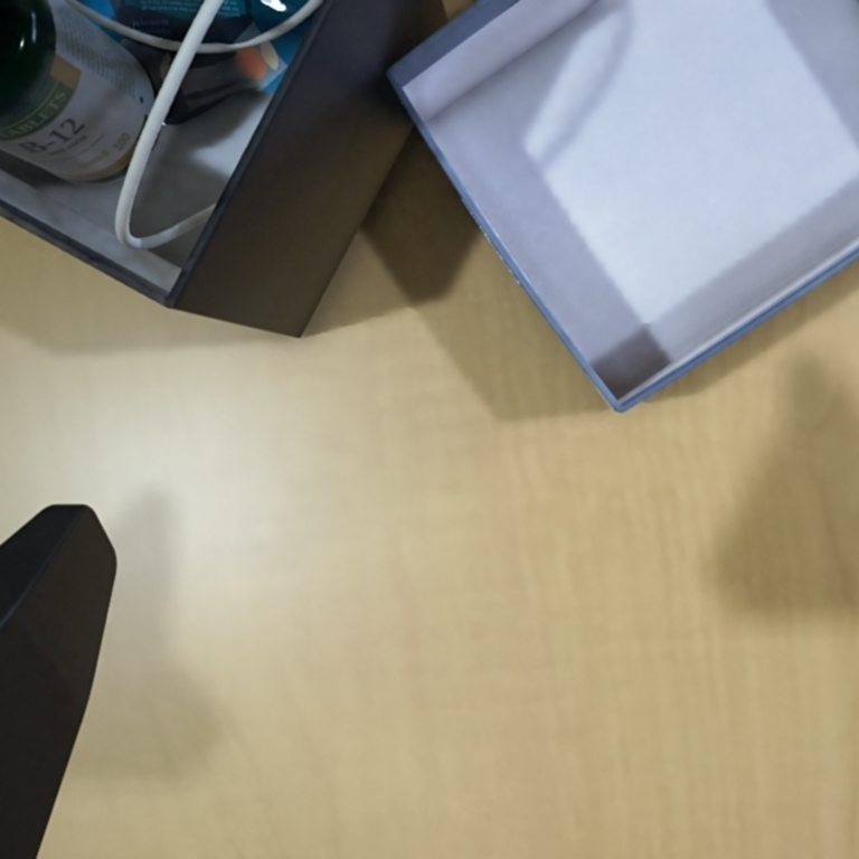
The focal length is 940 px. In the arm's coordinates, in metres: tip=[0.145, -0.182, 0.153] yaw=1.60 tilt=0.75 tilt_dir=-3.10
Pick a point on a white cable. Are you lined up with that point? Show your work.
White cable: pixel (191, 44)
Spot straight below the gripper: (550, 442)
Error right in the picture ≈ -0.068 m
Error up in the picture ≈ 0.086 m
Picture right, in the arm's axes = (cos(yaw), sin(yaw)) = (cos(1.60), sin(1.60)) = (-0.029, 1.000)
Picture up, in the arm's axes = (-sin(yaw), cos(yaw)) = (-1.000, -0.029)
Move = error right * picture right + error up * picture up = -0.068 * (-0.029, 1.000) + 0.086 * (-1.000, -0.029) = (-0.084, -0.070) m
Target = tip + move = (0.145, -0.182) + (-0.084, -0.070) = (0.061, -0.252) m
Length of the move = sqrt((-0.084)^2 + (-0.070)^2) = 0.109 m
Lined up (within 0.02 m)? 0.109 >= 0.02, so no
